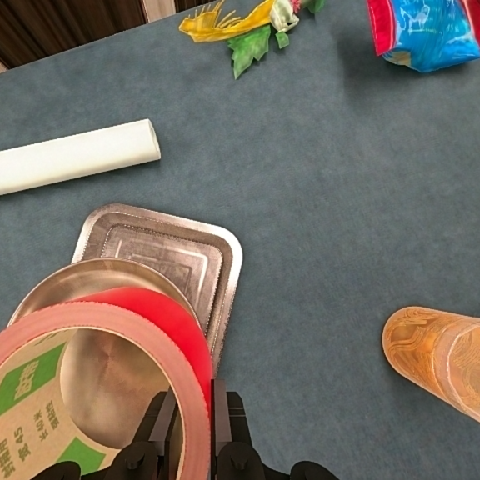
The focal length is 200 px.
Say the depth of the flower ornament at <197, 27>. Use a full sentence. The distance between the lens and the flower ornament at <197, 27> is 9.3in.
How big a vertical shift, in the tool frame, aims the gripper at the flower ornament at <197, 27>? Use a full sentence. The up/down offset of the flower ornament at <197, 27> from the tool axis, in the tool frame, is 13.3in up.
